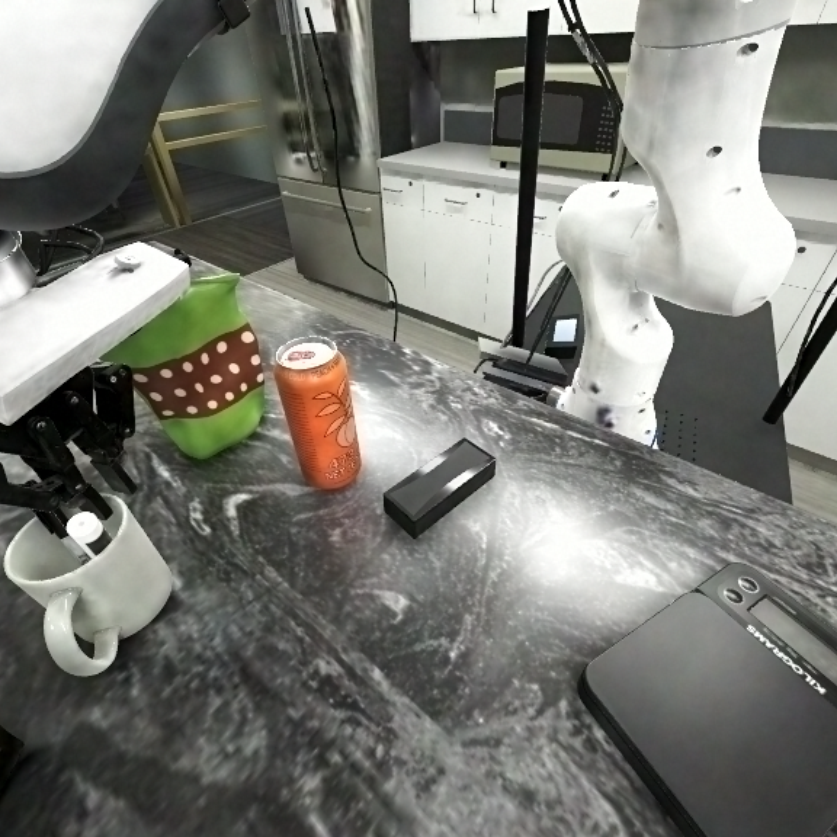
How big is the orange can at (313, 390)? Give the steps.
True size: about 15.7 cm
Edges: (303, 337), (333, 488)
Size in the image = sqrt((333 - 303)^2 + (488 - 337)^2) = 154 px
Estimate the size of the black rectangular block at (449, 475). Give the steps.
True size: about 12.1 cm
Edges: (393, 520), (483, 449)
Size in the image = sqrt((483 - 393)^2 + (520 - 449)^2) = 115 px
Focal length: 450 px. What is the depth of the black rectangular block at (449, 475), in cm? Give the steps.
Distance from the camera = focal length * true size / size in the image = 450 * 12.1 / 115 = 47.3 cm
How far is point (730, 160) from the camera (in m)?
0.395
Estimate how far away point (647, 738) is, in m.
0.279
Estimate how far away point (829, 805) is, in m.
0.252
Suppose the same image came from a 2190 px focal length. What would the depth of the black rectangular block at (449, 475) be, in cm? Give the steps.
Distance from the camera = focal length * true size / size in the image = 2190 * 12.1 / 115 = 230.4 cm
